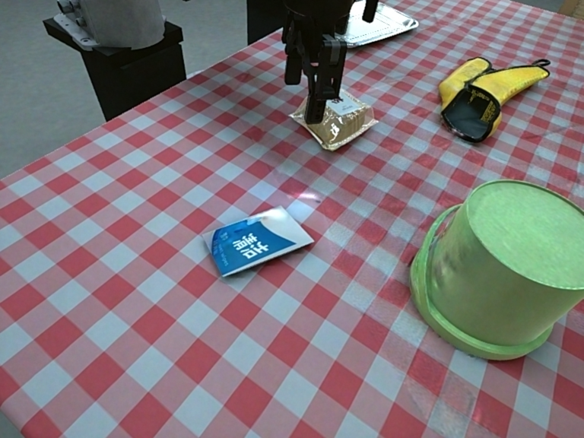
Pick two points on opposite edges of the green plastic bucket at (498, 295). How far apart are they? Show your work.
Actual size ≈ 15.9 cm
Edge pixels: (500, 179), (500, 345)
Apparent size = 345 - 179 = 166 px
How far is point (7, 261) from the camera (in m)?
0.388
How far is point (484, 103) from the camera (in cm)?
66.4
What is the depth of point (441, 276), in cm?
35.1
